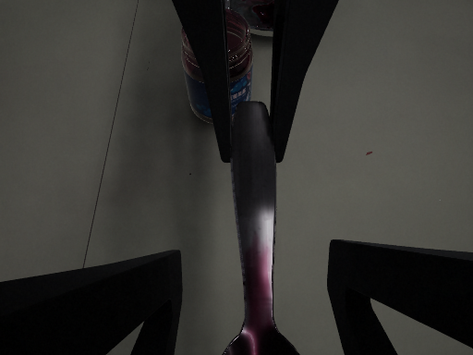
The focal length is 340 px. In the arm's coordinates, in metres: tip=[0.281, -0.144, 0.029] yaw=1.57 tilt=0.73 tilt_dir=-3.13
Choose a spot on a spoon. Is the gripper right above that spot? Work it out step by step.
Spoon: at (258, 161)
Going straight down, the gripper lands at: (252, 280)
Gap right in the picture ≈ 0.002 m
Gap up in the picture ≈ 0.042 m
Picture right, in the arm's axes = (cos(yaw), sin(yaw)) = (cos(1.57), sin(1.57)) = (0.001, 1.000)
Picture up, in the arm's axes = (-sin(yaw), cos(yaw)) = (-1.000, 0.001)
Move = gap right · picture right + gap up · picture up = 0.002 · (0.001, 1.000) + 0.042 · (-1.000, 0.001) = (-0.042, 0.002) m
Goal = tip + move = (0.281, -0.144) + (-0.042, 0.002) = (0.239, -0.142) m
Length of the move = √((-0.042)² + 0.002²) = 0.042 m
Lined up (within 0.02 m)? 0.042 ≥ 0.02, so no
